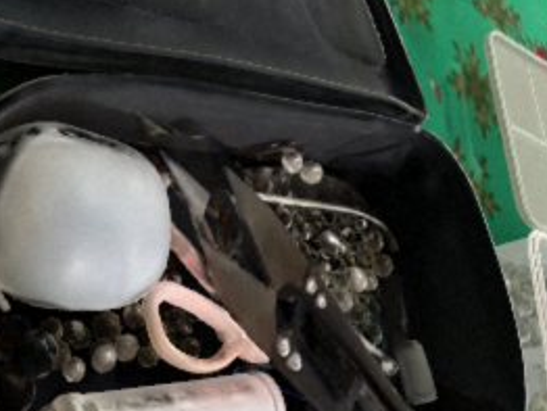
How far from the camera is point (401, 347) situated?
0.966 feet

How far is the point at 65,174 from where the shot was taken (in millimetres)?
185

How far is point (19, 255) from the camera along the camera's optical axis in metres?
0.178

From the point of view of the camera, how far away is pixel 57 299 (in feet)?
0.610

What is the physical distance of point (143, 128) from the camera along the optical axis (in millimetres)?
234

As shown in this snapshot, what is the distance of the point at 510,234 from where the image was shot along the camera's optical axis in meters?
0.381

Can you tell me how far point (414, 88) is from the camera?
30.5cm

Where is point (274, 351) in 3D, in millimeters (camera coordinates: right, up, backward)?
(0, -36, -227)

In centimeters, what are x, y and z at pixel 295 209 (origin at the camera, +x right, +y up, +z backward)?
(0.7, -0.1, -27.5)

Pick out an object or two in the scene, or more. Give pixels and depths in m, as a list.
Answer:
- white rounded block [46, 218]: 0.180 m
- black thread snips [268, 240]: 0.233 m
- pink-handled small scissors [230, 351]: 0.218 m

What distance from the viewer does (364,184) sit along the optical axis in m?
0.310
